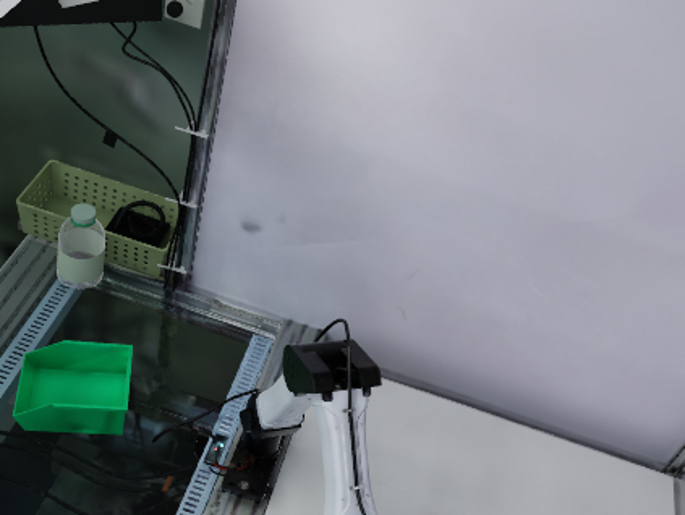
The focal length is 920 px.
I'm trying to figure out if the plastic bottle near (73, 263) or point (280, 428) is closer to the camera. Which? -> point (280, 428)
If I drew a straight line from point (460, 496) to the plastic bottle near (73, 263), how long would it be in feet? Number only. -> 2.6
The green parts bin near (83, 381) is how far from the camera in feet? Number only. -> 5.2
